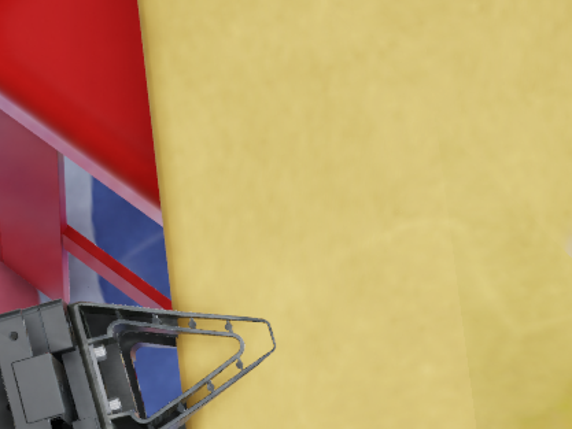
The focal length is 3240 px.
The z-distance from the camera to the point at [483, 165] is 4.1 feet.
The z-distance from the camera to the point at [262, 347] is 4.0 feet.
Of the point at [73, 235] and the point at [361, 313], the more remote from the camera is the point at [73, 235].
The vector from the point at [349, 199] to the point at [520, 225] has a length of 0.2 feet.
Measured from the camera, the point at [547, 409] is 4.0 feet away.
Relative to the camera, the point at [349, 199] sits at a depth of 4.1 feet.
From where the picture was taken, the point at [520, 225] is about 4.0 feet away.
